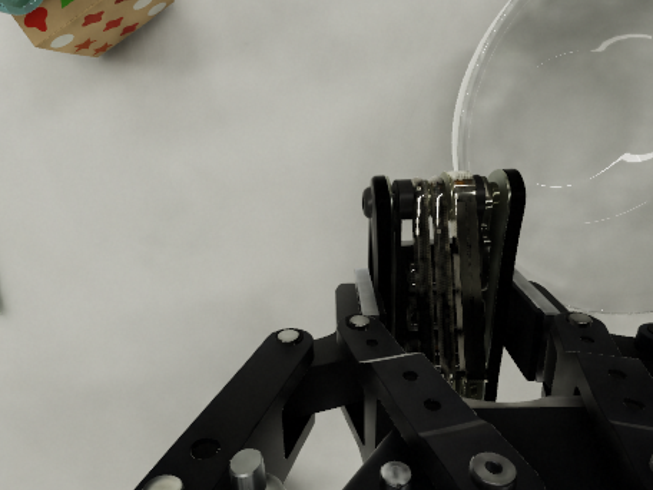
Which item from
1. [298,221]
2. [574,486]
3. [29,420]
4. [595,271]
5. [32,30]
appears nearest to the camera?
[574,486]

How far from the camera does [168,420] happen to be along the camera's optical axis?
320 mm

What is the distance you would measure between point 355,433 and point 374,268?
5.0 centimetres

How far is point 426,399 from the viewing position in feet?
0.269

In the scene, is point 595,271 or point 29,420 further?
point 29,420

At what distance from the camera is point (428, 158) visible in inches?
10.28

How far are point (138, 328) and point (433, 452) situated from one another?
0.885ft

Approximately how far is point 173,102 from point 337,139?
0.093 m

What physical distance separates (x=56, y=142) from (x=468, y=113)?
22.7 centimetres

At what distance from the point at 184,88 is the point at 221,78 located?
0.071 feet

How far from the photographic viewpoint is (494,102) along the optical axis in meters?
0.239

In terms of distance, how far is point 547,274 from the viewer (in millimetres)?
213

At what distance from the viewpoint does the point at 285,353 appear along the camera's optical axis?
0.107 meters

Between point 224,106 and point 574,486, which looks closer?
point 574,486

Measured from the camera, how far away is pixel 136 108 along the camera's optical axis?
0.256 metres

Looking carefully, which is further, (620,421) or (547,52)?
(547,52)

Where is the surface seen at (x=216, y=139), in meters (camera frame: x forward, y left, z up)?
(0.260, 0.062, 0.060)

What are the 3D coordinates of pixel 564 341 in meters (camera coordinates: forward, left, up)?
(0.109, -0.057, -0.023)

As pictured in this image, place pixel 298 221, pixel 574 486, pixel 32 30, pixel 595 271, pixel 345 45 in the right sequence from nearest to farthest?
pixel 574 486 → pixel 32 30 → pixel 595 271 → pixel 345 45 → pixel 298 221

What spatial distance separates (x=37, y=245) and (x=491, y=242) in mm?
269

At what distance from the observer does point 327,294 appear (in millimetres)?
288

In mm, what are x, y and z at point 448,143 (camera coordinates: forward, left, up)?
(259, -69, 57)

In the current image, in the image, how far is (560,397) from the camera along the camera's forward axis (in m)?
0.093
